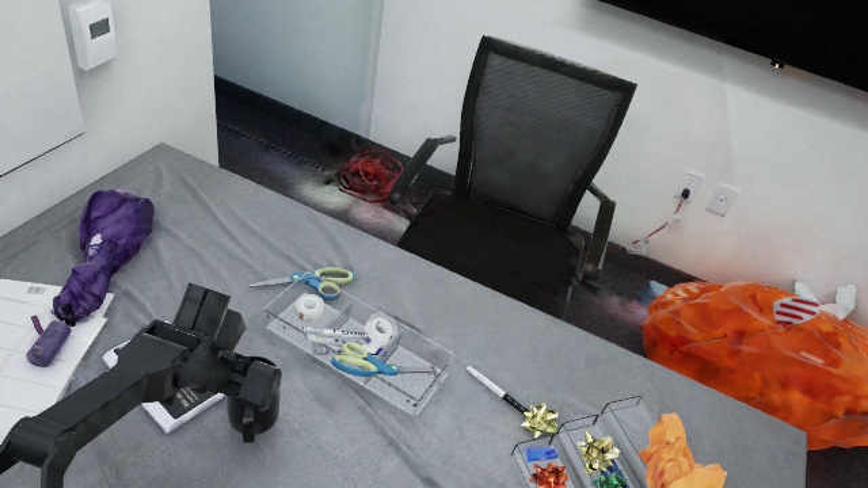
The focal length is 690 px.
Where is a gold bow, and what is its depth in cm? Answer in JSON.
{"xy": [547, 418], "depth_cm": 119.3}
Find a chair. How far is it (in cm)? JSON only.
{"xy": [554, 140], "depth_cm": 196.1}
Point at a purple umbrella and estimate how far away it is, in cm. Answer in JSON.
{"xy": [129, 217], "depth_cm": 133.8}
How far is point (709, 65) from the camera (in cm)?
216.0
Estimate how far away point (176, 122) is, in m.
1.664
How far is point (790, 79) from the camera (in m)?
2.080
